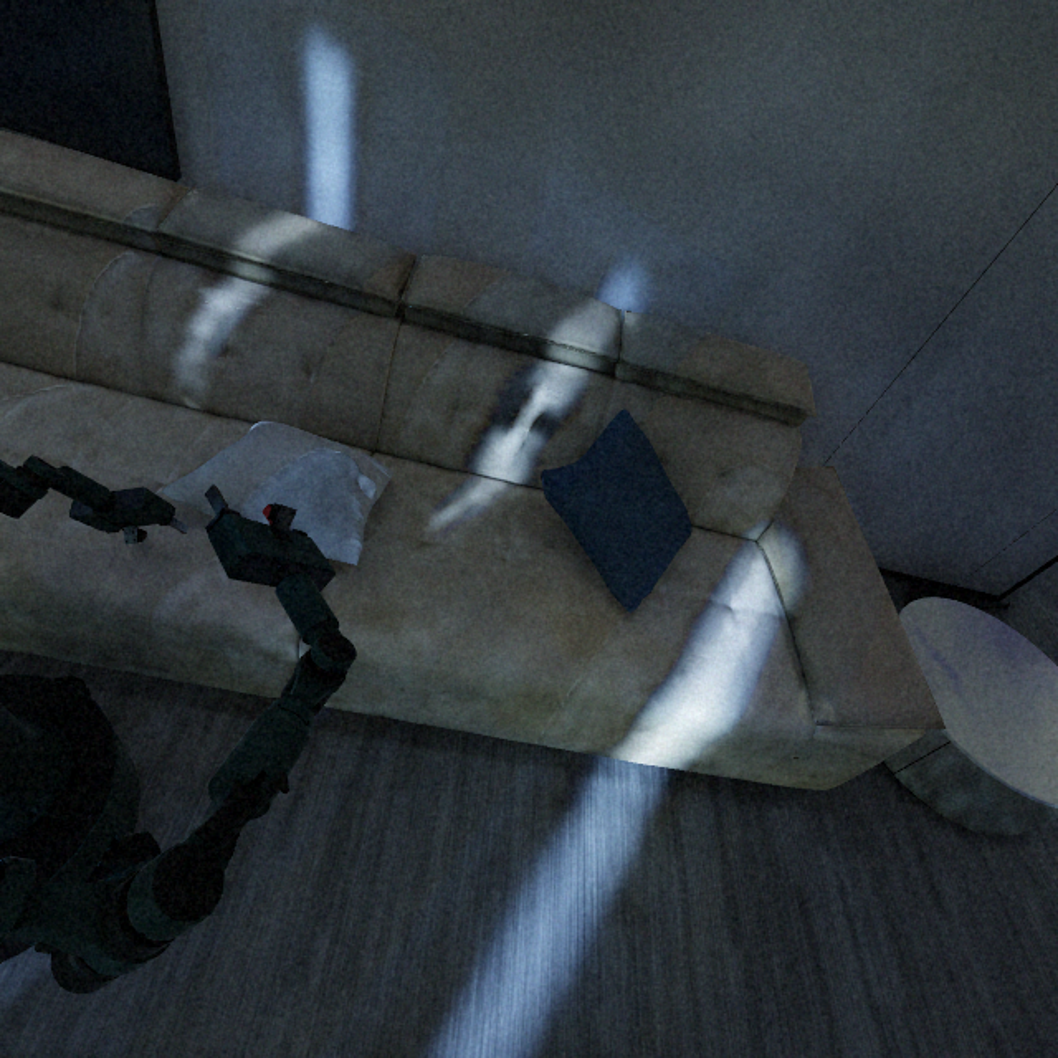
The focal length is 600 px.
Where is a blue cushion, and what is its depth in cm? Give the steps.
Location: (650, 518)
Edge pixels: (586, 453), (666, 568)
Span in pixels = sqrt((666 - 586)**2 + (568 - 453)**2) = 140 px
Actual span ~ 36.6 cm
Depth = focal length * actual span / span in pixels = 600 * 36.6 / 140 = 156.9 cm
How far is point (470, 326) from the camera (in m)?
1.616
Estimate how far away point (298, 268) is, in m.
1.522
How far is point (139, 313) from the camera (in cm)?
151.6
